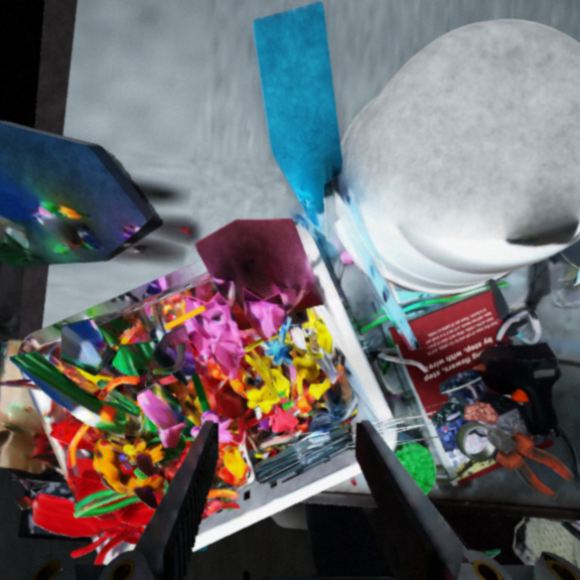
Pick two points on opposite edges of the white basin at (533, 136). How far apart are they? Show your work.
Physical size ≈ 25.9 cm
Endpoints: (407, 61), (556, 253)
Size in pixels = sqrt((556 - 407)^2 + (253 - 61)^2) = 243 px
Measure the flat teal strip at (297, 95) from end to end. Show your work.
Physical size ≈ 31.3 cm
Endpoints: (287, 11), (313, 225)
Size in pixels = sqrt((313 - 287)^2 + (225 - 11)^2) = 216 px
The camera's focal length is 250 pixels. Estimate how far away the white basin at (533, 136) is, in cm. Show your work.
Distance = focal length * physical size / size in pixels = 250 * 25.9 / 243 = 26.6 cm
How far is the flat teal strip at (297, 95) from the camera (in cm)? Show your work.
Distance = focal length * physical size / size in pixels = 250 * 31.3 / 216 = 36.2 cm
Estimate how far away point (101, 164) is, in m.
0.310
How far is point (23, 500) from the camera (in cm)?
28.4
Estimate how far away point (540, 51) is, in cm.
25.7
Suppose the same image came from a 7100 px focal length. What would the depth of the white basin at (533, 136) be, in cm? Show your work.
Distance = focal length * physical size / size in pixels = 7100 * 25.9 / 243 = 756.7 cm
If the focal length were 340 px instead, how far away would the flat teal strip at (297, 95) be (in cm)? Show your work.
Distance = focal length * physical size / size in pixels = 340 * 31.3 / 216 = 49.3 cm
